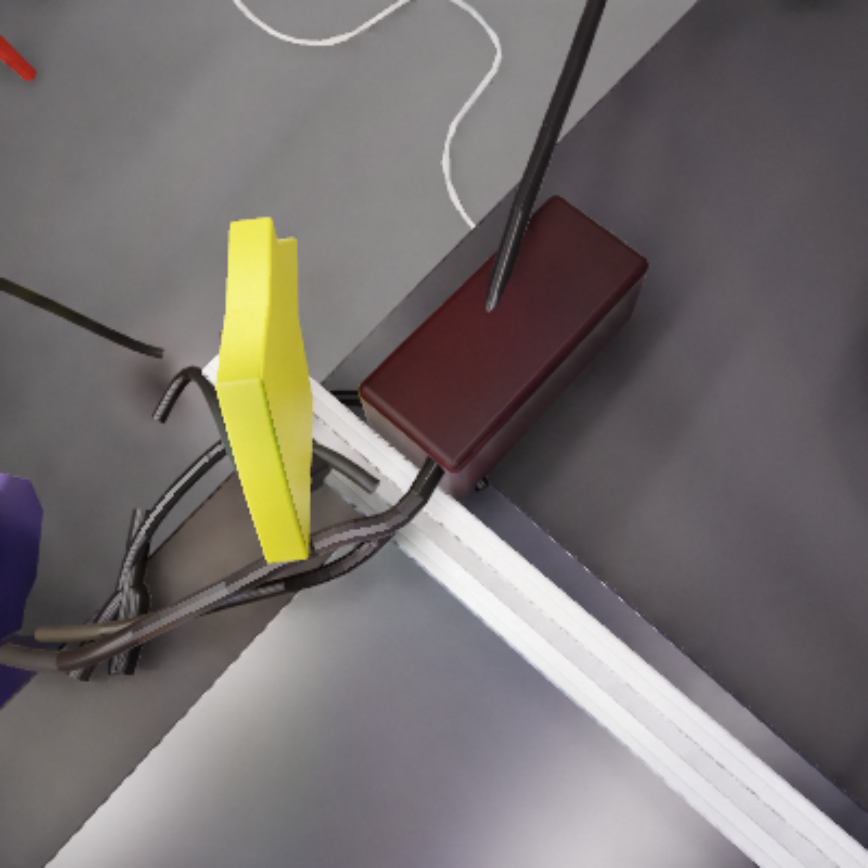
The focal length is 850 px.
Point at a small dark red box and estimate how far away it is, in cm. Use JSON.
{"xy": [489, 391], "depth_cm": 28.8}
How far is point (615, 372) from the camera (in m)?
0.345
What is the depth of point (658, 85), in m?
0.377
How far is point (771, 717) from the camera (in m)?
0.308
